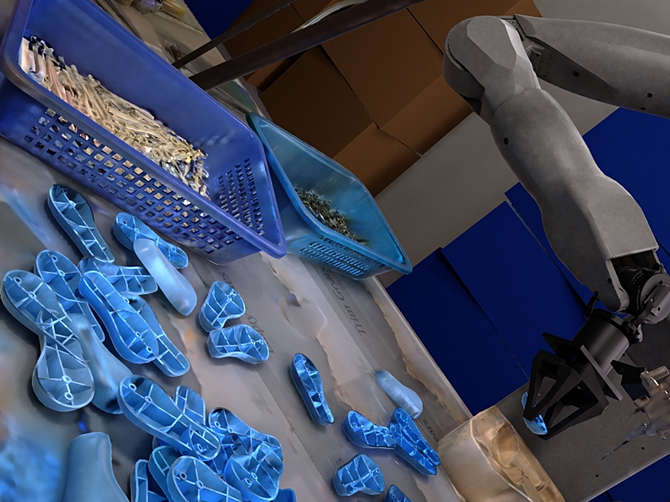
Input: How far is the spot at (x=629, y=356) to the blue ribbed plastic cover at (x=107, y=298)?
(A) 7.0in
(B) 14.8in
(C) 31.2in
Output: C
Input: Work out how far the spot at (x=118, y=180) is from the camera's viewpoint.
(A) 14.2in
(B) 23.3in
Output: B
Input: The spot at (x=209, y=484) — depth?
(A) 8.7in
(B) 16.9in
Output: B
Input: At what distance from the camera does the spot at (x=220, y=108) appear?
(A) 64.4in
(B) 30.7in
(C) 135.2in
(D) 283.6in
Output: B
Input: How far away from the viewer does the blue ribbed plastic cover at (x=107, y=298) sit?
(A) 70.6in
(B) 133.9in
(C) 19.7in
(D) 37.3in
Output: C
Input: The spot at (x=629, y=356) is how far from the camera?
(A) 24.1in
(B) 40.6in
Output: B
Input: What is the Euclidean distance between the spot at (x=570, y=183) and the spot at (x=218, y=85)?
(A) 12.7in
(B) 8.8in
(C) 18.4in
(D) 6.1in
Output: C
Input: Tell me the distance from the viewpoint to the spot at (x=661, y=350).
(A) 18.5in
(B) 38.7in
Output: B
